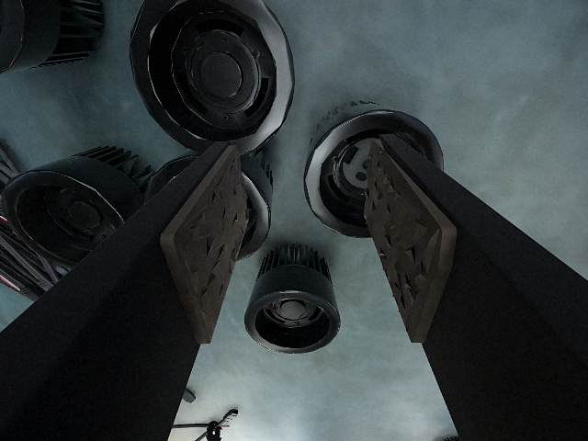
depth of the spot at (53,192) 14.6cm
Looking at this photo, is the black cup housing near (282,315) or the spot at (288,78) farther from where the picture was taken? the black cup housing near (282,315)
I want the one farther from the camera, the spot at (484,415) or the spot at (297,129). the spot at (297,129)
Checking: how far is the black cable near (15,242) from my camera right now? 19.5cm
